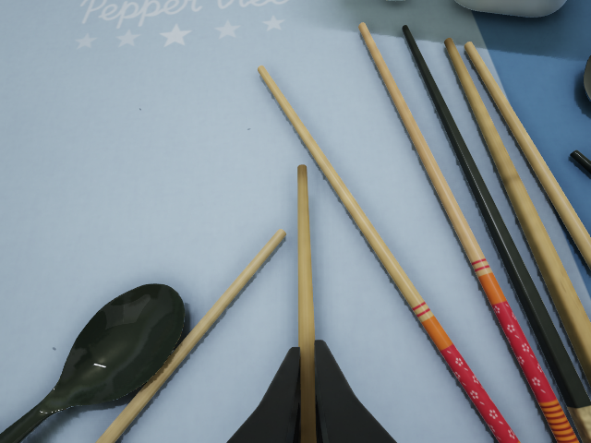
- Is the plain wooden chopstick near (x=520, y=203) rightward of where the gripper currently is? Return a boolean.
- true
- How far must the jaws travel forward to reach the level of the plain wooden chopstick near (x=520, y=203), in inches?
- roughly 2 in
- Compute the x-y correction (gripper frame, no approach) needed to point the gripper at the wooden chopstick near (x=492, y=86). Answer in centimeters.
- right 9 cm, then up 8 cm
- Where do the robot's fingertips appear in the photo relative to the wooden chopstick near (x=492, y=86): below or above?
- below
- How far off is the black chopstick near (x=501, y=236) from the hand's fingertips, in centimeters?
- roughly 9 cm
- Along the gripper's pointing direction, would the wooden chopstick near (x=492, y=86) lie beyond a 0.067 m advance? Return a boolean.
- true
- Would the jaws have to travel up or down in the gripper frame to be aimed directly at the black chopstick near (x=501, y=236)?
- up
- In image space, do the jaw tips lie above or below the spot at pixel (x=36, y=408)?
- above
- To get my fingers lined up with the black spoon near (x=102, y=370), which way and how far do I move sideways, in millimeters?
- left 78 mm
